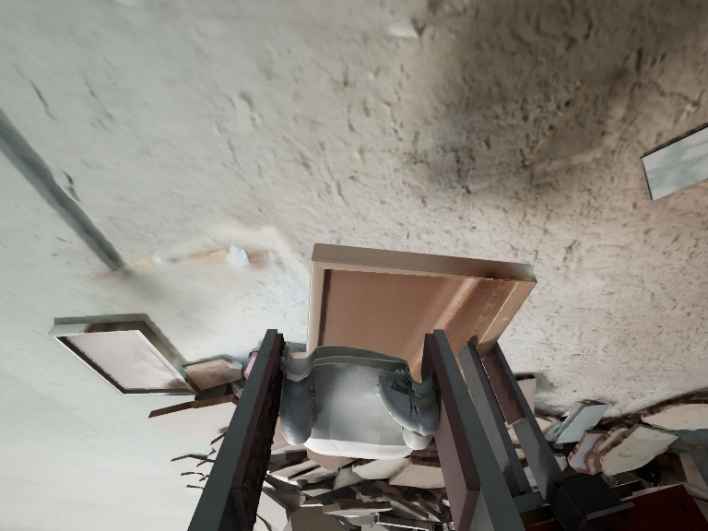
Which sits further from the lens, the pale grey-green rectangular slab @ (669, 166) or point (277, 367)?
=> Looks like the pale grey-green rectangular slab @ (669, 166).
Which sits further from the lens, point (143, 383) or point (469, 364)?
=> Looks like point (143, 383).
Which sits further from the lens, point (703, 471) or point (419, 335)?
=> Looks like point (703, 471).
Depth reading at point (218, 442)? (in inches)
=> Estimated at 23.2 inches.
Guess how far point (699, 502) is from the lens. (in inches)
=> Around 25.2 inches.
